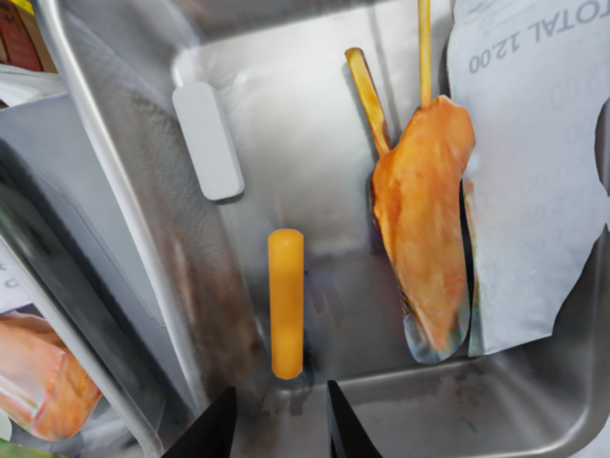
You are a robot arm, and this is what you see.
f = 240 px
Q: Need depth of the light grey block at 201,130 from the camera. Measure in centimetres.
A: 12.2 centimetres, roughly.
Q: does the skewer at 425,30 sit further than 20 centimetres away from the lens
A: No
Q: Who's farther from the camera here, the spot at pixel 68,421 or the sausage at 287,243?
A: The more distant is the spot at pixel 68,421.
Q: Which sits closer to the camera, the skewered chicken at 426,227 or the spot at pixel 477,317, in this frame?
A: It looks like the skewered chicken at 426,227 is nearer.
